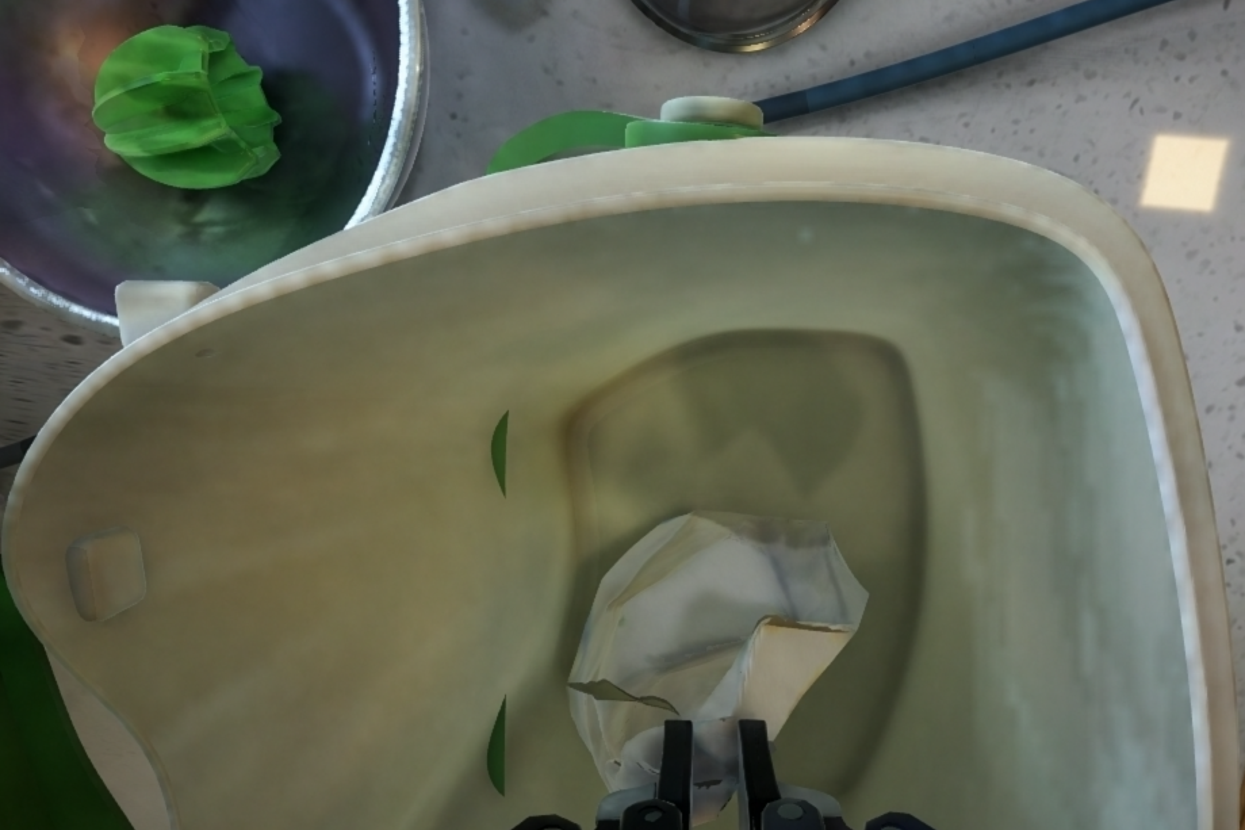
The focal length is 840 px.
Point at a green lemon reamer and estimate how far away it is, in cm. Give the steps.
Location: (195, 130)
Edges: (186, 27), (186, 188)
Apparent size = 188 - 27 = 161 px
Real size: about 5.5 cm
Depth = focal length * real size / apparent size = 840 * 5.5 / 161 = 28.7 cm
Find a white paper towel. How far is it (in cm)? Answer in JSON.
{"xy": [670, 619], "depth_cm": 26.7}
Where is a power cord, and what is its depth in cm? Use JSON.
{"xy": [1133, 0], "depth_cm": 26.8}
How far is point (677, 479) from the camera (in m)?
0.346
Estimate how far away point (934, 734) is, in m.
0.294
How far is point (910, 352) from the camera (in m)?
0.297
